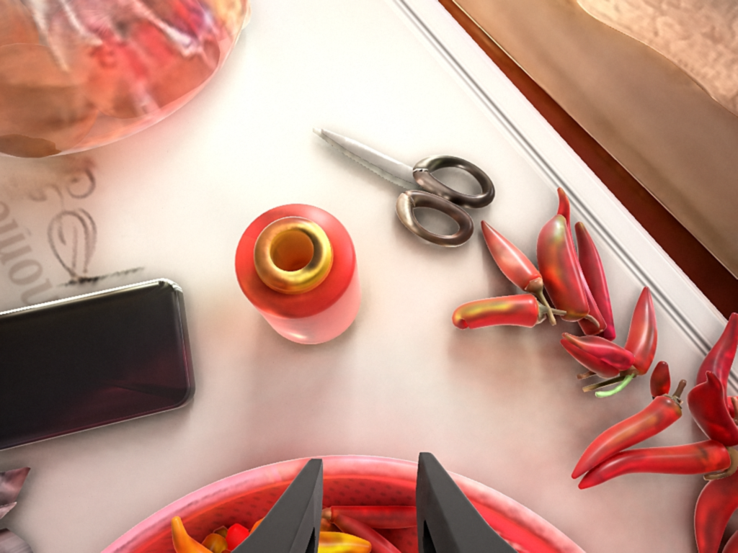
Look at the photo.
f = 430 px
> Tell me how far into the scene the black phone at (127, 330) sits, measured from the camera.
265 millimeters
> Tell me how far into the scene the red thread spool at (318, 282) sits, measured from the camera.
193 millimeters
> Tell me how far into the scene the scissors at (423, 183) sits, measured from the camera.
299 millimeters
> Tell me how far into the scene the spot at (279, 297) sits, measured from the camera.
192 millimeters
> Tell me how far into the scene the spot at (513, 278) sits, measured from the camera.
274 millimeters
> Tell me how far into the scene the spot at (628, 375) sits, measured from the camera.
259 millimeters
